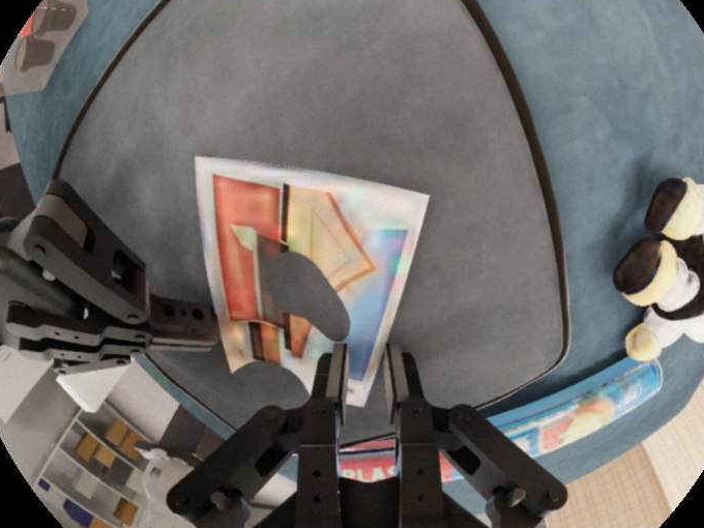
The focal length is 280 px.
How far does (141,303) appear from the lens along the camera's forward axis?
8.5 cm

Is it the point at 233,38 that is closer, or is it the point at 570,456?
the point at 233,38

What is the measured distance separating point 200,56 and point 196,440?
0.487 m

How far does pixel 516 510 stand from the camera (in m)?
0.055

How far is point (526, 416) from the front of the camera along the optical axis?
0.153 metres

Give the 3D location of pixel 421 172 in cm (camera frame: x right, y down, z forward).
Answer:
(2.6, -3.4, 9.8)

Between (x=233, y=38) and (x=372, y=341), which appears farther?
(x=372, y=341)

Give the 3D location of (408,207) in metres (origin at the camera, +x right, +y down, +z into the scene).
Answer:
(0.021, -0.021, 0.103)

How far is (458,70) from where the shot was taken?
3.08 inches

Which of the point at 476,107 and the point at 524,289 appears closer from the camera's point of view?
the point at 476,107

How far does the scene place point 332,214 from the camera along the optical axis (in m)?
0.109

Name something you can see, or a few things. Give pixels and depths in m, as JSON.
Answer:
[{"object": "picture card", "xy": [338, 228], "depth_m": 0.111}, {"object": "plastic food wrap roll", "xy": [554, 414], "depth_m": 0.133}]

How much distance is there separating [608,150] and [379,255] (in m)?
0.124

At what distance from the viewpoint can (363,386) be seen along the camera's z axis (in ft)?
0.513

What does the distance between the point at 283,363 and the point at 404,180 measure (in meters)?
0.122

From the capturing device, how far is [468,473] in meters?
0.082

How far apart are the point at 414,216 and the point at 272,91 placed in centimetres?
7.3

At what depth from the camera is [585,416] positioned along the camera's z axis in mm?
129
